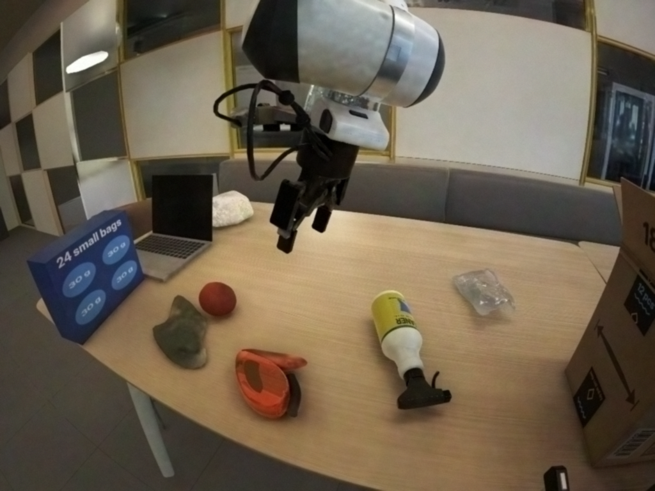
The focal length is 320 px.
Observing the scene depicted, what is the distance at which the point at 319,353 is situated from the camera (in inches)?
21.35

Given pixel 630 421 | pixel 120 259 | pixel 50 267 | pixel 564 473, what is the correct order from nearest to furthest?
pixel 564 473 < pixel 630 421 < pixel 50 267 < pixel 120 259

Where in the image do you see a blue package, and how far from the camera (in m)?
[101,259], 0.595 m

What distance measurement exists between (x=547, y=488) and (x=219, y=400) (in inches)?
17.67

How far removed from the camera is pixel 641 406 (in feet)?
0.69

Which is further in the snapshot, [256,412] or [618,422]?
[256,412]

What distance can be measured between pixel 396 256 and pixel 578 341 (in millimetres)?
518

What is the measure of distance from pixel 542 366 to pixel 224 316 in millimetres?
635

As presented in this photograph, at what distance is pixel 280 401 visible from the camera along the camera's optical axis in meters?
0.41

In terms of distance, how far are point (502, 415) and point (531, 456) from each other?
0.08 m

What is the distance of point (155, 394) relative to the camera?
17.33 inches

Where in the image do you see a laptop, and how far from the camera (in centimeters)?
(173, 197), 96.1 centimeters

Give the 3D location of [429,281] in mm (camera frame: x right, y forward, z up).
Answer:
(245, 741, -87)

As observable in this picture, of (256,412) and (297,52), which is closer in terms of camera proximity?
(297,52)

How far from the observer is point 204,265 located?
0.83 m

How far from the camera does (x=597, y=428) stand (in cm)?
28.8

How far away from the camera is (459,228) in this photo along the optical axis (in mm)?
1025

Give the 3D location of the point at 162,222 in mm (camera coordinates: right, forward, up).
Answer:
(-562, 993, 77)

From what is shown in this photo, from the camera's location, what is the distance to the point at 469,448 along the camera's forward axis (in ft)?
1.15

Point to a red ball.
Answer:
(218, 296)
